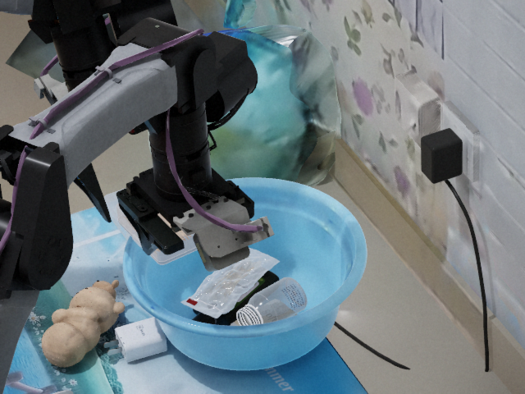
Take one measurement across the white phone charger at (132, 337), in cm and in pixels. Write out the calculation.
Physical size ≈ 4.0 cm
Edge pixels: (129, 324), (139, 358)
Size in the image = √((139 − 129)² + (358 − 324)²) = 35 px
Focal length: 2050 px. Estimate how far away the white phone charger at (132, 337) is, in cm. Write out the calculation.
Depth = focal length × physical size ÷ size in the image = 2050 × 4.0 ÷ 35 = 234.3 cm
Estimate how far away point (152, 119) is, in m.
1.950
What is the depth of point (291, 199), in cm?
226.9
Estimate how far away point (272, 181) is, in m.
2.271
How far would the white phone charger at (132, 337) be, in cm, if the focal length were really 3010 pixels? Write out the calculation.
Depth = focal length × physical size ÷ size in the image = 3010 × 4.0 ÷ 35 = 344.0 cm
